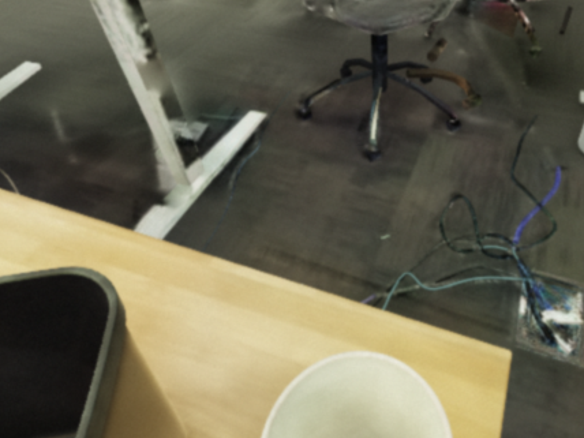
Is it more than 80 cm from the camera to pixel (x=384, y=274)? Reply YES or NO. YES
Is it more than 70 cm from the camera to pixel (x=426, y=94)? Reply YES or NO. YES
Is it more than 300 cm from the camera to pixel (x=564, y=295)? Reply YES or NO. NO
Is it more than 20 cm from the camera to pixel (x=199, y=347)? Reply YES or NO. YES
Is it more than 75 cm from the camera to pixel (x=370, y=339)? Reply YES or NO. NO
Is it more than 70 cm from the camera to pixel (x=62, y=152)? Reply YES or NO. YES
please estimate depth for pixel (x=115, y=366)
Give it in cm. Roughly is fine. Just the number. 23
